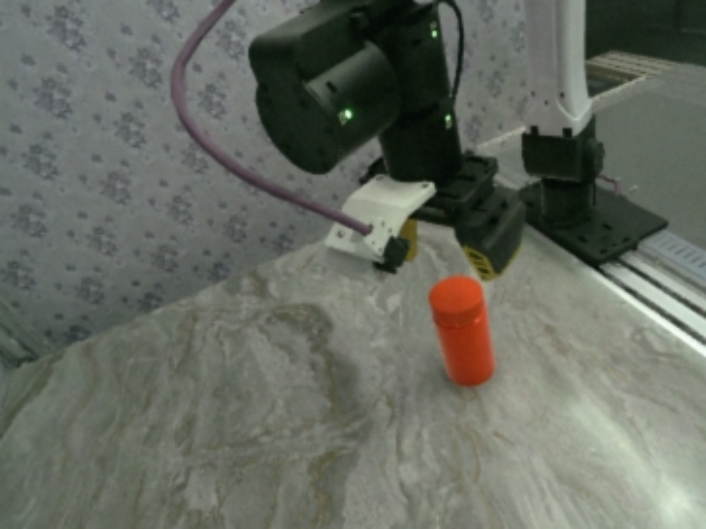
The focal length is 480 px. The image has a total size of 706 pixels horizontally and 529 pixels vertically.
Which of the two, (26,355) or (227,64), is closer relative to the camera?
(227,64)

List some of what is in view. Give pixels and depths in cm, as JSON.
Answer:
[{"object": "orange bottle cap", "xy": [462, 291], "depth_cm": 42.7}, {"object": "orange pill bottle", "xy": [464, 351], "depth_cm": 43.8}]

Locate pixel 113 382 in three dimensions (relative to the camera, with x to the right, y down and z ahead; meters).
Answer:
(-0.297, 0.151, 0.652)

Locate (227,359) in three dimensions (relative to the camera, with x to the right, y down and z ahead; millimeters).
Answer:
(-150, 119, 621)

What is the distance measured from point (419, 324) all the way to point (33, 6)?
1.895ft

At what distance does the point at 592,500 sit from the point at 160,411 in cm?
47.2

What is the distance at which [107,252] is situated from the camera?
777 mm

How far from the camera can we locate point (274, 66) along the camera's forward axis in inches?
9.45

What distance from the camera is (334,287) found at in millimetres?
671

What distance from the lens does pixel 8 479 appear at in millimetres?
574

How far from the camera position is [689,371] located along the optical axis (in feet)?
1.336

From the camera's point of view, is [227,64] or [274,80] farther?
[227,64]

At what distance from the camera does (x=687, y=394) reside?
391mm

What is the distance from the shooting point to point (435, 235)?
699mm

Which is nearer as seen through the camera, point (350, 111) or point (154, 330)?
point (350, 111)

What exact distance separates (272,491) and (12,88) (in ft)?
1.873

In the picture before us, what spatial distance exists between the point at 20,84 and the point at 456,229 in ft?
1.970

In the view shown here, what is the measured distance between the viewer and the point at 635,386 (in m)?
0.414
